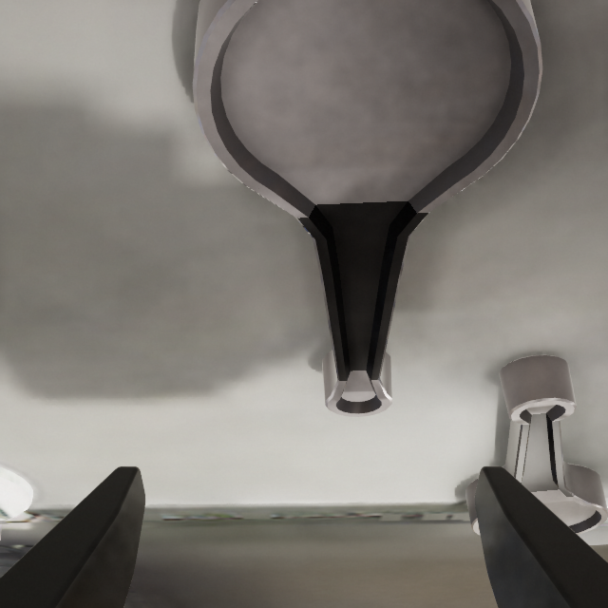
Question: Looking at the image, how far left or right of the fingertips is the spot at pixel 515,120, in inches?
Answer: Right: 1.3in.

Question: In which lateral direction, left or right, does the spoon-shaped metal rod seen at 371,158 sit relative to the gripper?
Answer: Right.

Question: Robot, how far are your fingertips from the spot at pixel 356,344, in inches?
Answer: 2.1in.

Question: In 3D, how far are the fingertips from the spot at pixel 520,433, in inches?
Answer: 4.4in.

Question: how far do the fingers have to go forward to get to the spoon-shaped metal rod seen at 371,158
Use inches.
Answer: 1.1in.

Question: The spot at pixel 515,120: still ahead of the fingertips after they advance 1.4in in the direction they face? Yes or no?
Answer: No.

